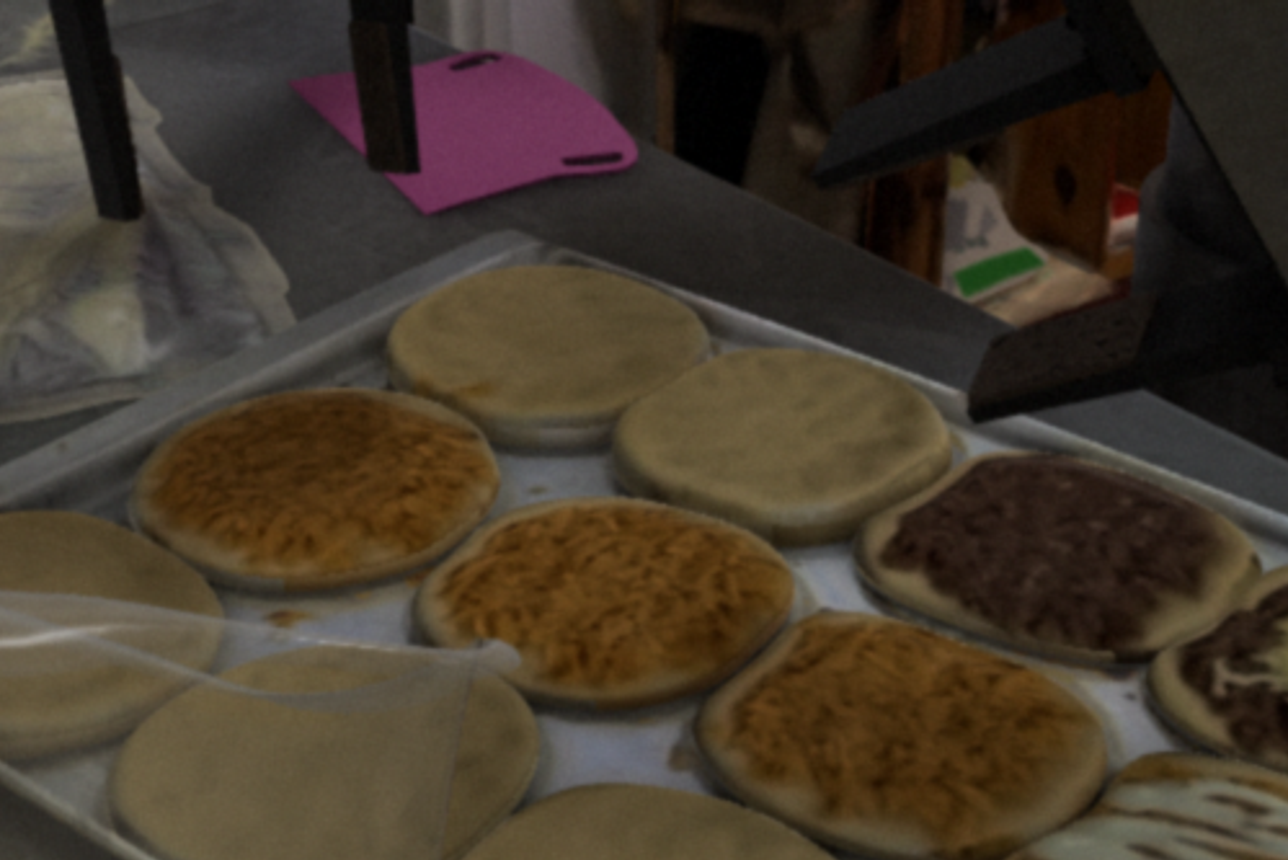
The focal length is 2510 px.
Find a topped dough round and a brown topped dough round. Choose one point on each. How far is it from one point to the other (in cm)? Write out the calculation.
Topped dough round: at (264, 517), depth ~ 71.2 cm
Brown topped dough round: at (1085, 520), depth ~ 72.0 cm
Gap across the image ~ 23.4 cm
Depth gap = 72.0 - 71.2 = 0.8 cm
Straight-line distance = sqrt(gap across the image**2 + depth gap**2) = sqrt(23.4**2 + 0.8**2) = 23.4 cm
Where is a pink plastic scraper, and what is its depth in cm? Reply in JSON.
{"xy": [463, 122], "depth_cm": 99.3}
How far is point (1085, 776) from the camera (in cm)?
62.5
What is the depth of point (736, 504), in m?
0.723
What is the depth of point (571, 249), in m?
0.901
